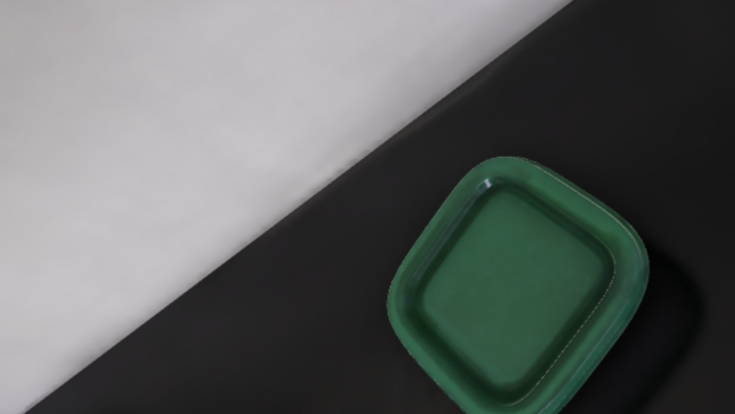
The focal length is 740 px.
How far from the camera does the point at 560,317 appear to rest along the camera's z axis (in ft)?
0.85

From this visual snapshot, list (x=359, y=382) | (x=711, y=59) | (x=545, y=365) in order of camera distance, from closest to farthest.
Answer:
(x=545, y=365) < (x=711, y=59) < (x=359, y=382)

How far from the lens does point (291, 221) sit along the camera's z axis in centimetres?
41.3

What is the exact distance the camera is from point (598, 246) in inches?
10.24

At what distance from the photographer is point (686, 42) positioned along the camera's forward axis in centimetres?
29.8

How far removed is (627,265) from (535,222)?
42mm

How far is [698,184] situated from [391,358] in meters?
0.15

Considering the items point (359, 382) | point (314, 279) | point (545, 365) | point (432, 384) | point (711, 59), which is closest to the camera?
point (545, 365)

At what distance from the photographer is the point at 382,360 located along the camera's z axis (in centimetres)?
34.4

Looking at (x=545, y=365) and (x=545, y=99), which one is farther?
(x=545, y=99)

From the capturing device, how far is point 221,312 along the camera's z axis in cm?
42.7

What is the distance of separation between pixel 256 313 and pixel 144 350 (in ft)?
0.33

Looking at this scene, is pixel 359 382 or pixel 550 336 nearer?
pixel 550 336

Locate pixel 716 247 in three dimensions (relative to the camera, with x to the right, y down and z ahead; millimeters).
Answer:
(125, 14, 266)

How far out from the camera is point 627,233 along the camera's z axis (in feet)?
0.82

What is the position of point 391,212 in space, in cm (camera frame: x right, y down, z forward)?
(1.2, 0.3, 36.8)

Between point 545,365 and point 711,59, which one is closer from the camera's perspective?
point 545,365

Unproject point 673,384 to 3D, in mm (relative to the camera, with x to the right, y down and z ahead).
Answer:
(108, 63, 261)

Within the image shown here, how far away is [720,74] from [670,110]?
0.02 meters

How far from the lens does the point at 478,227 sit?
293 mm

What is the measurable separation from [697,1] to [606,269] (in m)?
0.12

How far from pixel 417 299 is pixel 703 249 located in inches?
4.29

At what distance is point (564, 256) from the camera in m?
0.27
